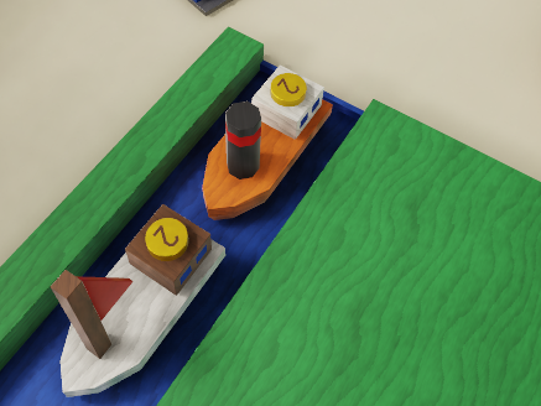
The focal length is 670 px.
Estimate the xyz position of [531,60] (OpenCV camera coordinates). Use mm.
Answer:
(164, -92, 423)

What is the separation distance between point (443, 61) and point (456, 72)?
1.1 centimetres

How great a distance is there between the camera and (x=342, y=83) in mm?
408

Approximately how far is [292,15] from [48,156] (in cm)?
18.2

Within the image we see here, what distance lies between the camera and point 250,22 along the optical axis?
43.0 centimetres

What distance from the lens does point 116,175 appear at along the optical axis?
339 millimetres

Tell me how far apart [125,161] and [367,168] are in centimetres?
12.4

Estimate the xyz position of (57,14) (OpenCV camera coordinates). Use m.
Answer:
(-0.142, -0.126, 0.427)

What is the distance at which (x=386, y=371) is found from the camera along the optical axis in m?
0.299

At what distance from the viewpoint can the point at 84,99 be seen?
39.4cm

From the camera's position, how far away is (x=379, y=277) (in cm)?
31.9

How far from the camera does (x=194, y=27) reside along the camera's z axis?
0.426 meters

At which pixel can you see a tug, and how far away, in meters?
(238,185), 0.342 meters

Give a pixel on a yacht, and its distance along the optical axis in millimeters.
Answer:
(131,318), 307 millimeters

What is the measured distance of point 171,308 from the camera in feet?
1.016
